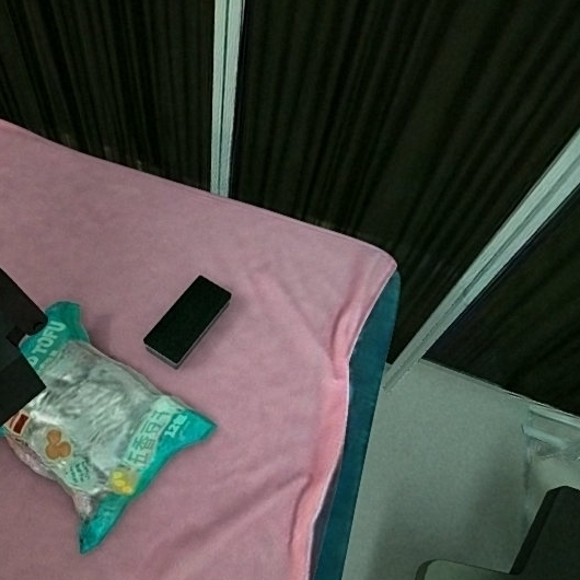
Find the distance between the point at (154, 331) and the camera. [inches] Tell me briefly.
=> The depth is 25.2 inches.
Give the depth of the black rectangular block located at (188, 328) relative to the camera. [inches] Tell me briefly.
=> 25.5 inches.
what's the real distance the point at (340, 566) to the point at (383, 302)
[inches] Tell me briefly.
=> About 13.1 inches, straight-line.
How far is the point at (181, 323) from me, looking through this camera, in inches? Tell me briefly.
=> Depth: 25.6 inches.
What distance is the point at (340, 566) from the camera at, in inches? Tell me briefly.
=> Looks like 22.5 inches.
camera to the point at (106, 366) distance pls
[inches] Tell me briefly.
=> Its depth is about 24.1 inches.
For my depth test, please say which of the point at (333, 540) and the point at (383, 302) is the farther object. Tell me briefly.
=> The point at (383, 302).
